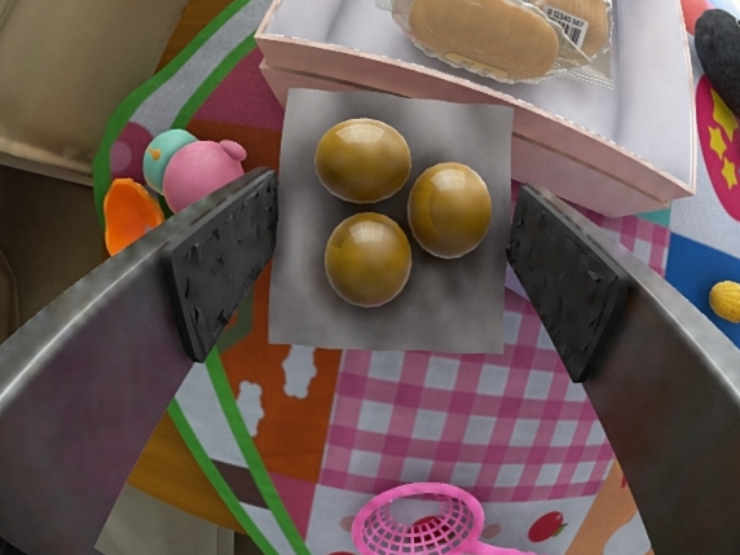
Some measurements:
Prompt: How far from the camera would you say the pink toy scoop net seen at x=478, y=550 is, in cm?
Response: ~15.4cm

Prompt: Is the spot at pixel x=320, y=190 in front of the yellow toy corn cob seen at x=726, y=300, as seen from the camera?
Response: Yes

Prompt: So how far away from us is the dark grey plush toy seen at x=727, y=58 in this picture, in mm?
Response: ~123mm

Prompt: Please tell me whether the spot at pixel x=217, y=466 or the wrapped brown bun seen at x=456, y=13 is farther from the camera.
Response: The spot at pixel x=217, y=466

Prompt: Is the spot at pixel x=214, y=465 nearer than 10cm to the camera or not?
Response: No

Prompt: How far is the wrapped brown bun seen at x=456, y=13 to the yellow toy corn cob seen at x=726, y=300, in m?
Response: ~0.245m

